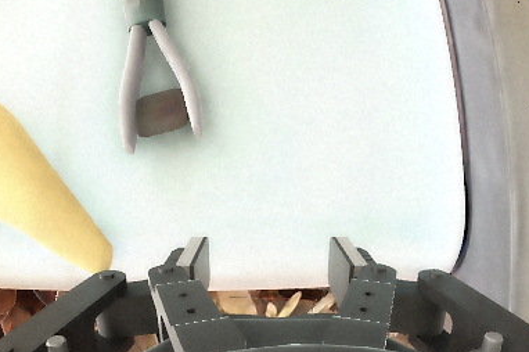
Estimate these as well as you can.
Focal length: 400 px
(1) What is the remaining forward travel for the fingers to reach the spot at (32,126)? A rough figure will do.
Solution: 3 inches
(2) how far do the fingers have to go forward to get to the spot at (315,136)
A rough figure will do.
Solution: 3 inches
(3) Does the peeled root at pixel (0,173) lie on the left-hand or right-hand side of the gripper?
Solution: left
(4) Side offset from my fingertips to the spot at (32,126)? A rough figure will do.
Solution: left: 6 inches
(5) Does the extended centerline of the gripper come within 1 inch of the spot at (258,243)?
Solution: yes
